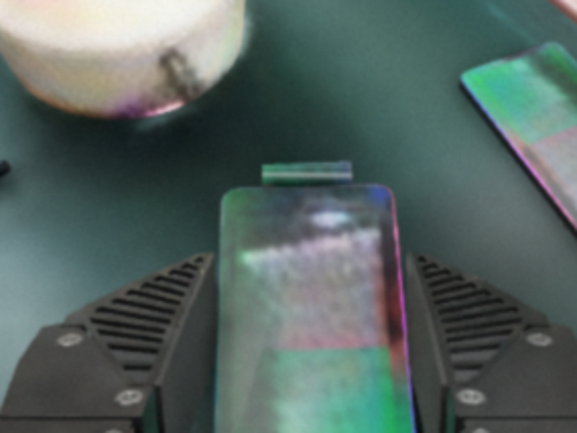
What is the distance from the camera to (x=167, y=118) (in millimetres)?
307

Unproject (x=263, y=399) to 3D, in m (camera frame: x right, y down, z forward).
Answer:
(-0.006, 0.046, 0.192)

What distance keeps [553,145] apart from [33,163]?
198 mm

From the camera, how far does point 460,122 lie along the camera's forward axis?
1.000 feet

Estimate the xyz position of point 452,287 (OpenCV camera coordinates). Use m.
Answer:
(0.038, 0.016, 0.174)

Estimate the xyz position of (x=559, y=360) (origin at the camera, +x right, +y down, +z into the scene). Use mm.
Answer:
(51, 27, 141)

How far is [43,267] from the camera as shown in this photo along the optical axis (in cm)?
27.0

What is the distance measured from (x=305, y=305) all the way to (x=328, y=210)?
0.099ft

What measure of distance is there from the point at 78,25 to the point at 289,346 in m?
0.14

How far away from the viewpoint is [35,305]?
261 millimetres

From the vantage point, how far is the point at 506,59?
0.32m

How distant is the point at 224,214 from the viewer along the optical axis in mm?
219

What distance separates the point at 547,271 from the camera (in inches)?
10.47

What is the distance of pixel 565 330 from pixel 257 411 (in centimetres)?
7.9

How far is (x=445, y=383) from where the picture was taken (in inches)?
5.29

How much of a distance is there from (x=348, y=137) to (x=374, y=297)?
111 mm

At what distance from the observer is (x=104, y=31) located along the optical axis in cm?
27.1

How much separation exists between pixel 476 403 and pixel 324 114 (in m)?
0.20

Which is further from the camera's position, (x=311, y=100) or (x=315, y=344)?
(x=311, y=100)
